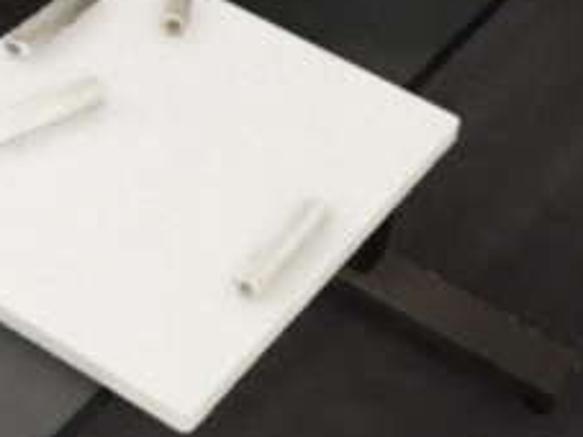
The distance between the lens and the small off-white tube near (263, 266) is 0.56m.
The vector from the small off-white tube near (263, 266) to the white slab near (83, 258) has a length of 0.07m.
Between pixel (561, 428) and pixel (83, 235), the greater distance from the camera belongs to pixel (561, 428).
